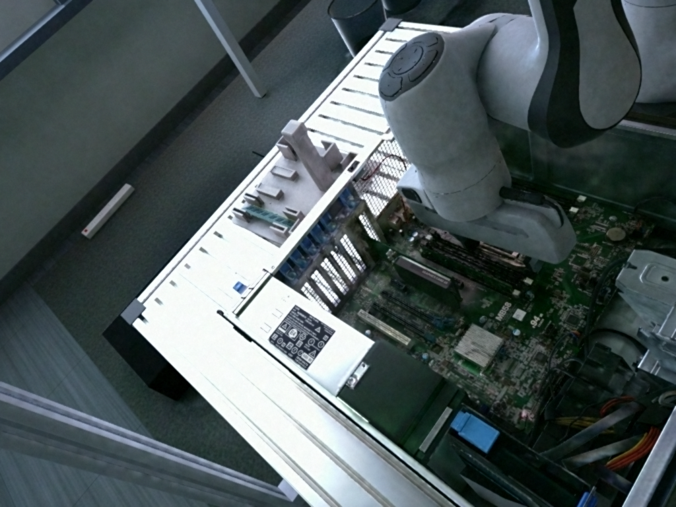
Tell me the distance between the camera and pixel <125, 279>. Tell me briefly.
=> Pixel <125, 279> sits about 86.8 inches away.
distance the graphics card seen at <430, 286> and pixel <125, 279>
Tell me briefly.
=> Around 76.3 inches, point to point.
What's the distance from my viewpoint to the graphics card seen at <430, 286>? Tell me briefly.
=> I'd say 23.3 inches.
Guess how far pixel <341, 187> is from the lens. Tell me briefly.
=> It's about 23.9 inches away.
